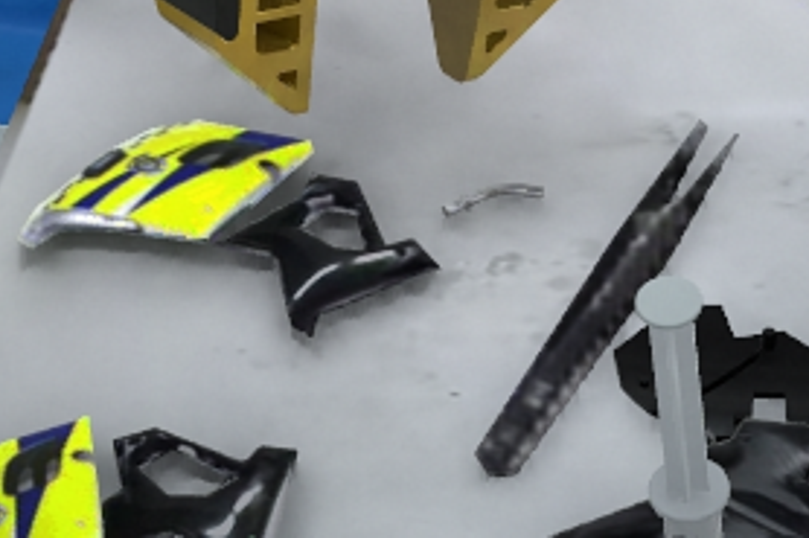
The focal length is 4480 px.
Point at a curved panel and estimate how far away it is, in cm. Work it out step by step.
Pixel: (132, 196)
Opposite edges: (87, 167), (424, 276)
Size in the image = √((424 - 87)² + (276 - 167)²) = 354 px
Physical size ≈ 8.8 cm
Distance from the camera = focal length · physical size / size in the image = 4480 · 8.8 / 354 = 111.4 cm
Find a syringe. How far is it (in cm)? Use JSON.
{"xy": [699, 495], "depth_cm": 87.6}
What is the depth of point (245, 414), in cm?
103.3
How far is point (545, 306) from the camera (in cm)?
105.9
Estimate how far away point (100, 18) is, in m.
1.148
